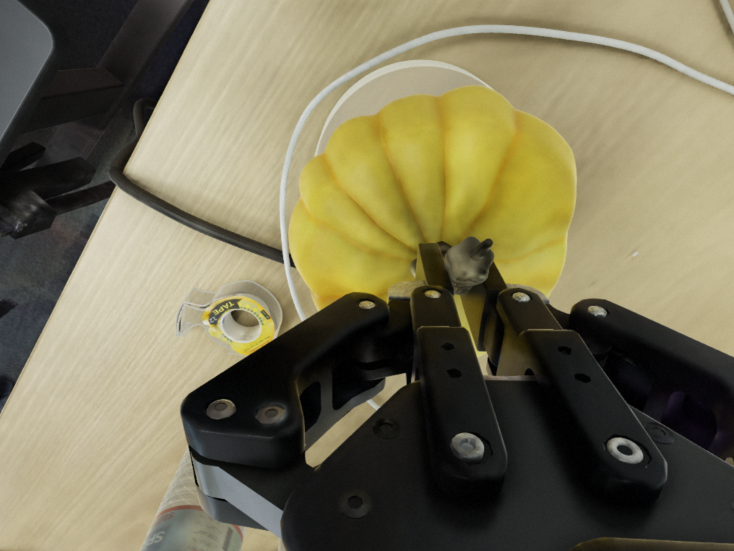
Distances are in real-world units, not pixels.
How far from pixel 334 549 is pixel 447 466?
0.020m

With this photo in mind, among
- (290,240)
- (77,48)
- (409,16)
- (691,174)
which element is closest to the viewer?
(290,240)

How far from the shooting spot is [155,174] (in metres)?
0.306

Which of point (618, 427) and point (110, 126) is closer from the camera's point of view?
point (618, 427)

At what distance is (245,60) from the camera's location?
274mm

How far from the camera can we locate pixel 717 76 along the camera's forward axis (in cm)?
27.3

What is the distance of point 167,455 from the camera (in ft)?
1.398

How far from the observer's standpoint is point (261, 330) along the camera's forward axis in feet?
1.107

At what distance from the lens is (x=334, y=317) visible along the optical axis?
114 millimetres

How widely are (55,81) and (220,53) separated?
2.228 feet

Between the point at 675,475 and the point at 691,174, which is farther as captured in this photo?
the point at 691,174

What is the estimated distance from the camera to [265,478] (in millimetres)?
82

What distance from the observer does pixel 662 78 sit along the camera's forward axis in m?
0.274

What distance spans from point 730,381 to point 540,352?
3.9cm

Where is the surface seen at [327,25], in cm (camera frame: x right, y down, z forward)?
(-2.3, -14.3, 26.5)

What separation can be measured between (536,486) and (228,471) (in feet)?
0.174

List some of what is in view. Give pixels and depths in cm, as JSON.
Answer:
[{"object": "white cable", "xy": [285, 175], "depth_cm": 27.4}, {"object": "black cable", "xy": [265, 251], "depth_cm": 30.7}, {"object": "small tape dispenser", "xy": [240, 294], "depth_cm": 32.4}]

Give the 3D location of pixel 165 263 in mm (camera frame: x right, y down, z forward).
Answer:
(-147, -9, 336)
